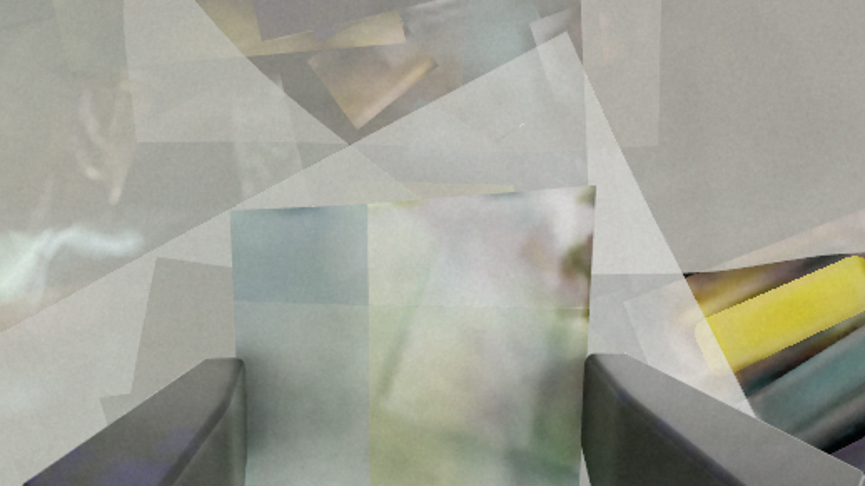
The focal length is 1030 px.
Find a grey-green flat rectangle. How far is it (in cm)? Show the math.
Location: (433, 406)
Edge pixels: (247, 406), (582, 392)
Size in the image = √((582 − 247)² + (406 − 392)²) = 335 px
True size ≈ 3.5 cm
Distance = focal length × true size / size in the image = 1030 × 3.5 / 335 = 10.8 cm
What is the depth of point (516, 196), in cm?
10.4
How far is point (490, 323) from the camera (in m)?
0.11
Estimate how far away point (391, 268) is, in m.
0.10
